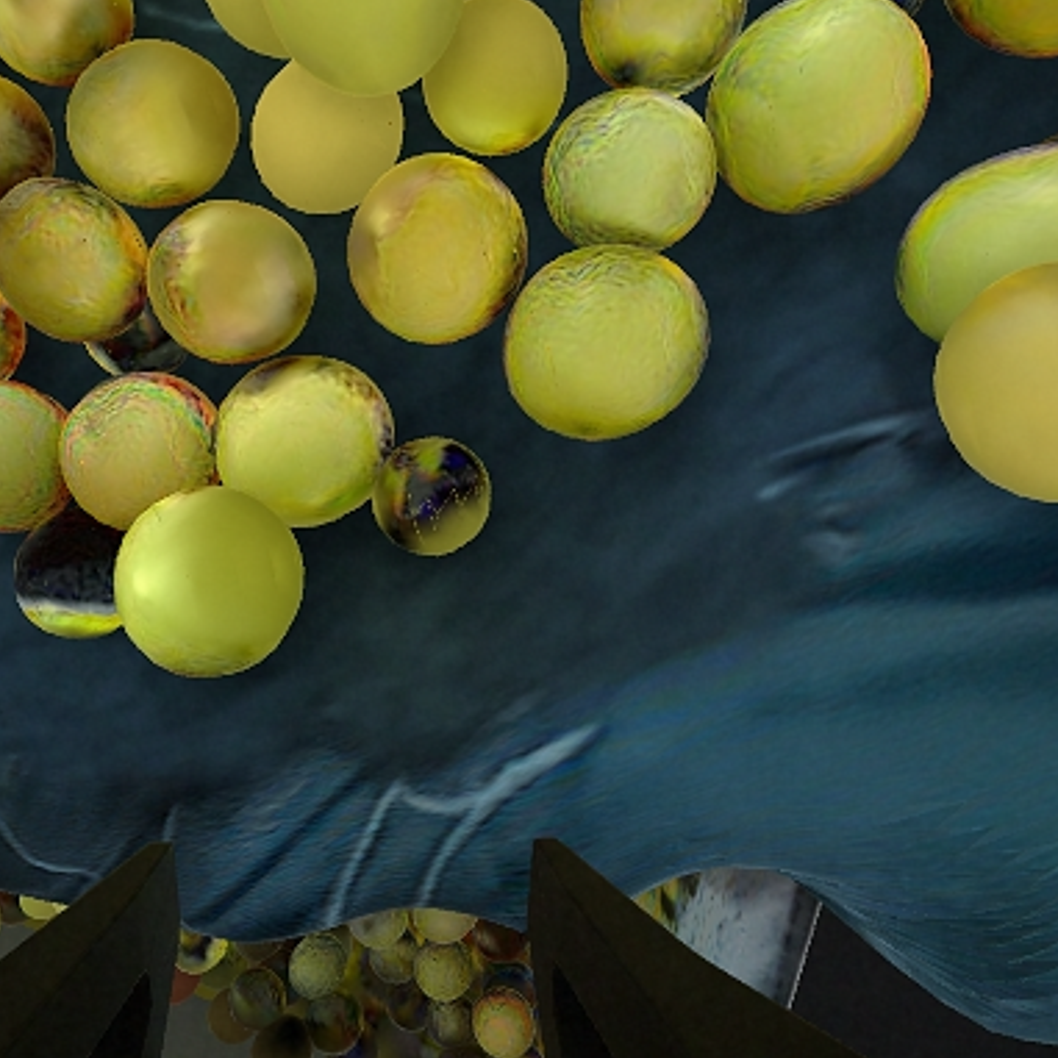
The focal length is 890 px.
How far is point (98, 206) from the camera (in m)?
0.17
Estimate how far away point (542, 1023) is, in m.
0.10
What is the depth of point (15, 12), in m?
0.18
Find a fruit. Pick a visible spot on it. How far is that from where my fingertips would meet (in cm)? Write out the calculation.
Where the fingertips would meet: at (355, 880), depth ≈ 11.1 cm
Fruit: at (231, 576), depth ≈ 15.7 cm
Ahead = object depth - fingertip depth = 15.7 - 11.1 = 4.6 cm
Right of the fingertips ≈ -2.4 cm
Down from the fingertips ≈ -3.6 cm
Distance = sqrt(ahead^2 + right^2 + down^2) = sqrt(4.6^2 + (-2.4)^2 + (-3.6)^2) = 6.3 cm
